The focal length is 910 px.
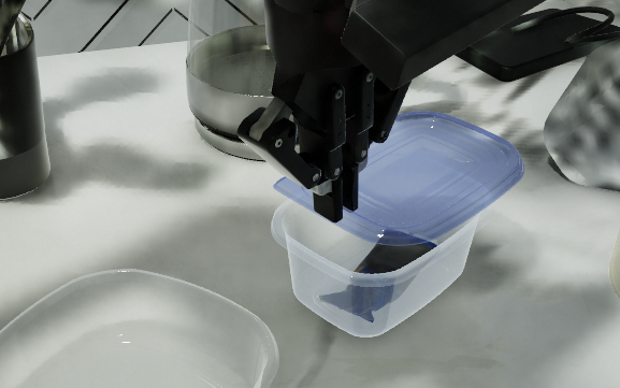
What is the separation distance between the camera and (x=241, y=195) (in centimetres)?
77.1

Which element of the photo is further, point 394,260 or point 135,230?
point 135,230

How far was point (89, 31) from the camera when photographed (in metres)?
0.988

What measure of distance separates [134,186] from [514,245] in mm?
320

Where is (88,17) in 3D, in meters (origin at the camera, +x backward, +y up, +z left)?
(-0.979, 0.189, 0.237)

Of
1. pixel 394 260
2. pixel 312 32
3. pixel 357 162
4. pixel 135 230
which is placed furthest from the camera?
pixel 135 230

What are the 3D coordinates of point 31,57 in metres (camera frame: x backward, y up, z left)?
(-0.713, 0.107, 0.217)

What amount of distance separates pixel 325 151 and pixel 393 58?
0.473 ft

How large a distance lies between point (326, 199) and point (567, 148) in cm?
30.2

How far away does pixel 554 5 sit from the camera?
1132mm

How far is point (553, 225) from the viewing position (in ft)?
2.438

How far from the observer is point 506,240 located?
725mm

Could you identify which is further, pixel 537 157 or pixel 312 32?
pixel 537 157

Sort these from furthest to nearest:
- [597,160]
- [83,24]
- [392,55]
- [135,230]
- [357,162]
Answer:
[83,24]
[597,160]
[135,230]
[357,162]
[392,55]

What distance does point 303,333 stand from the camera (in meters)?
0.630

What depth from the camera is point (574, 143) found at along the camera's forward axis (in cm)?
78.9

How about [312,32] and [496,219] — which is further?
[496,219]

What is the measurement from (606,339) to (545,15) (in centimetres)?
50.6

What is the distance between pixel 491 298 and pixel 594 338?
0.077 metres

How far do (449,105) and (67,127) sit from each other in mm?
372

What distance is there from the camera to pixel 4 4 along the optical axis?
2.159 feet

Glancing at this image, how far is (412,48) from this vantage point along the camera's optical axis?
40.6 cm

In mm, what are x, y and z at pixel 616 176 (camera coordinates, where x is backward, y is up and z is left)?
(-780, 15, -261)
